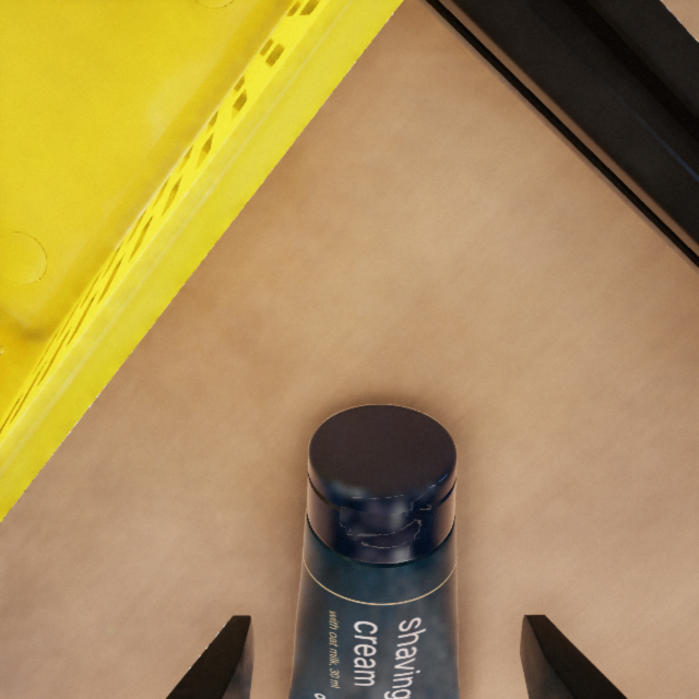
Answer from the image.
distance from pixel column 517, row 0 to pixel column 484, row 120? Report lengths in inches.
1.0
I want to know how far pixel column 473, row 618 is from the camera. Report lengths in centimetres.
15.9
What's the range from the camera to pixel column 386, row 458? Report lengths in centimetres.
11.7
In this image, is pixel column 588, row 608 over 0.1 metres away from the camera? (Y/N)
Y
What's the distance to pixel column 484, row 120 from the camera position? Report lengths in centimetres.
11.9
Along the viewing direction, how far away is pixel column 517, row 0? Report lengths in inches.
3.7
